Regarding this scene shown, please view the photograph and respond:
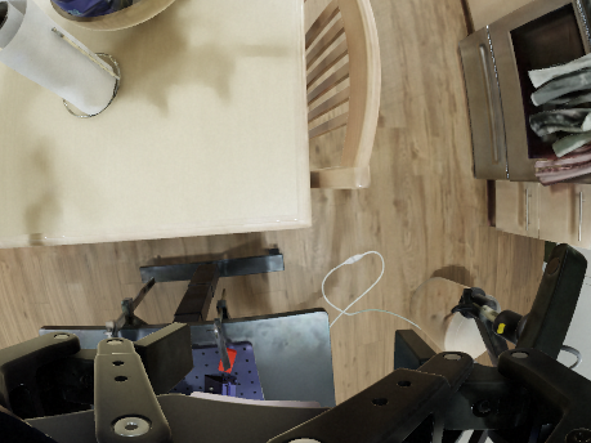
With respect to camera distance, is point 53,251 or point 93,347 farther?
point 53,251

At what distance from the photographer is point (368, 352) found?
1475 mm

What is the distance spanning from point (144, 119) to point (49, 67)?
0.216 meters

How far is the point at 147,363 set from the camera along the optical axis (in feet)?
0.289

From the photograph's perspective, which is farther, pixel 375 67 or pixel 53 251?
pixel 53 251

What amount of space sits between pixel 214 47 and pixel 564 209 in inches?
52.39

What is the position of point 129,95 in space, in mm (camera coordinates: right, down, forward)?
(-299, -218, 473)

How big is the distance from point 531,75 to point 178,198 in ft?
3.998

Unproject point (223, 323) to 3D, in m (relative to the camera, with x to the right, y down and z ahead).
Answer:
(-0.130, 0.181, 0.527)

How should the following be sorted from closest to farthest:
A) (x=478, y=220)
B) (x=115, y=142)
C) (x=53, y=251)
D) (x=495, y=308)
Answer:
(x=495, y=308) < (x=115, y=142) < (x=53, y=251) < (x=478, y=220)

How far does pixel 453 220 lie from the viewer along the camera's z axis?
4.779 feet

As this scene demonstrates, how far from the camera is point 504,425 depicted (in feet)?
0.189

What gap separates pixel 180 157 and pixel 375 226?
3.478ft

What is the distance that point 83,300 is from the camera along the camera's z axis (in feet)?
4.046

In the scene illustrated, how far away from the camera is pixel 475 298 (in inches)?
12.47

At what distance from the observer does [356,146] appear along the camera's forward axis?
0.450 metres

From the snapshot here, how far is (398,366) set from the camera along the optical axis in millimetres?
106
